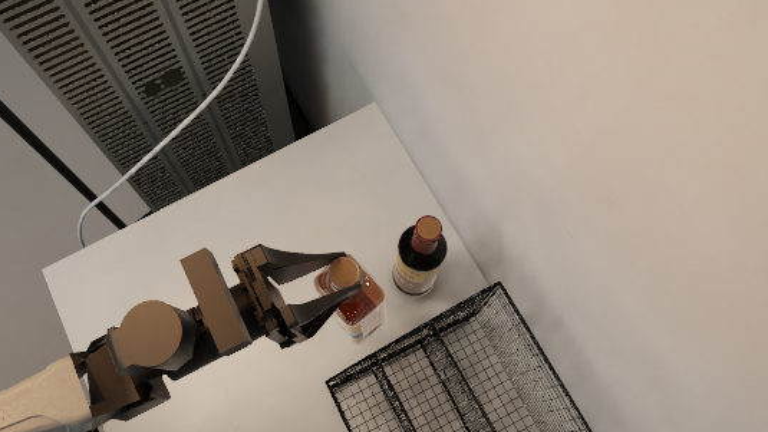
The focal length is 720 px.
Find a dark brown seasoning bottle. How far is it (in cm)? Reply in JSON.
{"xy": [421, 259], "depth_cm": 89.9}
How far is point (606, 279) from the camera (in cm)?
68.9
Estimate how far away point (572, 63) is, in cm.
56.6
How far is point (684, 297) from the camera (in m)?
0.574
